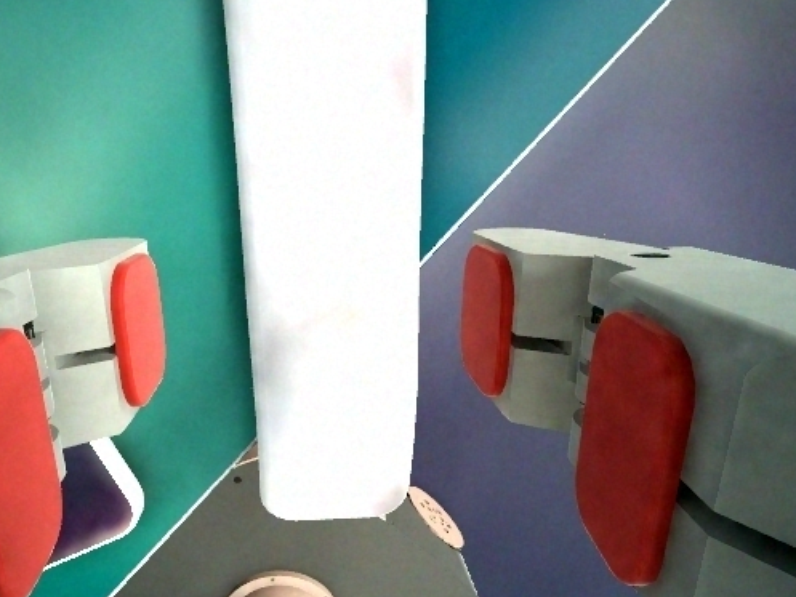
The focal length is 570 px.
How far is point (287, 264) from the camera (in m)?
0.179
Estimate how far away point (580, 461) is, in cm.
8.0
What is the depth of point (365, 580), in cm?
88.8
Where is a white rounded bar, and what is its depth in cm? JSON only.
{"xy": [329, 47], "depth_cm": 15.9}
